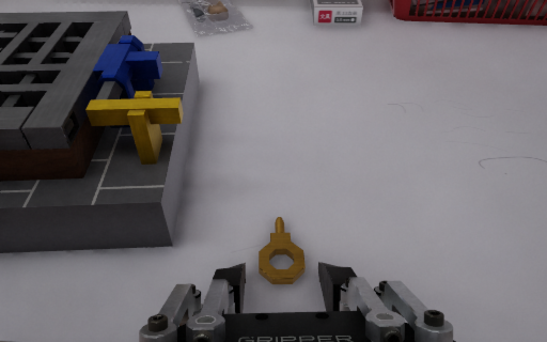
Tell me the distance from the viewpoint to the yellow handled rod located at x=100, y=115. Measure in cm. No need to be exact. The depth of the yellow handled rod located at x=100, y=115 is 22 centimeters.
How far off is the red basket located at x=400, y=12 from whoever took this picture? Measure in cm. No need to be exact. The red basket located at x=400, y=12 sits 49 centimeters from the camera.
Identify whichever of pixel x=532, y=199 and pixel x=520, y=311 lies farther from the camera. Of the two, pixel x=532, y=199 and pixel x=520, y=311, the farther is pixel x=532, y=199.
Now find how far the grey lattice blue block located at x=62, y=81 is from the ring bolt located at x=294, y=251. Measure in cm. No need to be exact. The actual distance between the ring bolt located at x=294, y=251 and the grey lattice blue block located at x=62, y=81 is close to 17 centimeters.
Which is the closer of the two, pixel x=328, y=300 or the grey lattice blue block located at x=62, y=81? Of pixel x=328, y=300 and the grey lattice blue block located at x=62, y=81, the lower depth value goes to pixel x=328, y=300.
